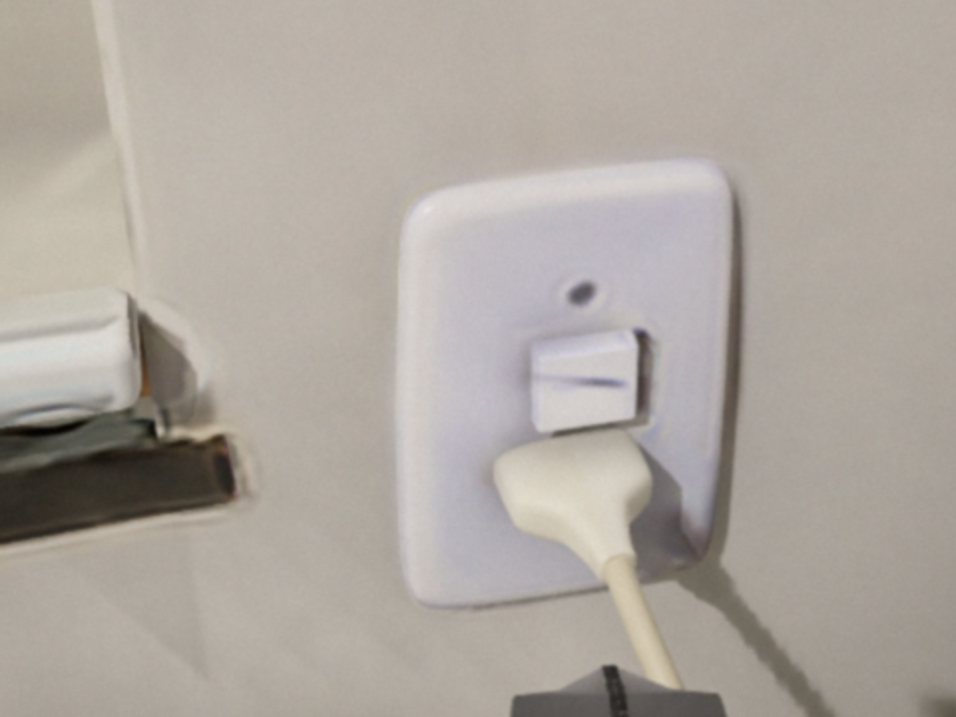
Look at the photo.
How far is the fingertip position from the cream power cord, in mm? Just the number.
146
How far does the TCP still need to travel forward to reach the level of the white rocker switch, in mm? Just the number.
144
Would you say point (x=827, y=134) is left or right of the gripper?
right
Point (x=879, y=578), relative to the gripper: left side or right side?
right
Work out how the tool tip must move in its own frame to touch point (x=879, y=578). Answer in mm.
right by 83, down by 42 and forward by 226
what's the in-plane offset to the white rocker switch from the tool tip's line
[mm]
left by 3 and up by 24
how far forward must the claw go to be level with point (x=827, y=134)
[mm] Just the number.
148
